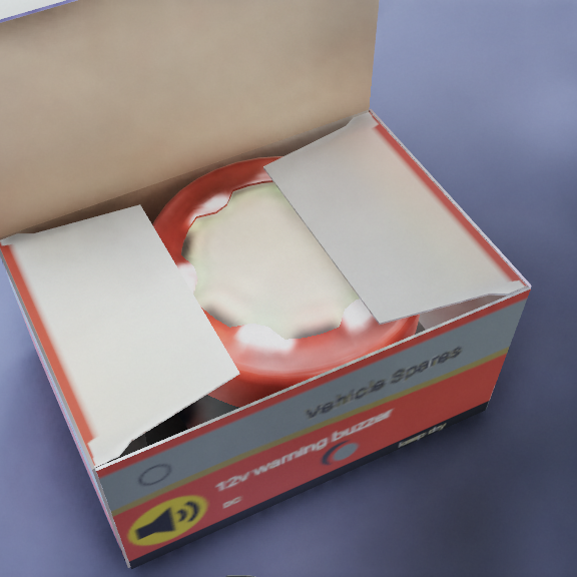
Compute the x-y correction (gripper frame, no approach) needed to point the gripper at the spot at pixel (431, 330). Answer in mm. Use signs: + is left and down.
(-31, -14)
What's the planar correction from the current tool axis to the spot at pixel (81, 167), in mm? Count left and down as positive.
(30, -36)
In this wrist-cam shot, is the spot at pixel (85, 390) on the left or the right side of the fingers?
left
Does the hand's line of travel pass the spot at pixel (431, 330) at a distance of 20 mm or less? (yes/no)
no
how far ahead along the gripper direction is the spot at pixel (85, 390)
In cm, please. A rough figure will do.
4
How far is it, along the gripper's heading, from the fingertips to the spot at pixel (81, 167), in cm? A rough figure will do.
7
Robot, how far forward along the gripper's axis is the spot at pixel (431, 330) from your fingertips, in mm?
51
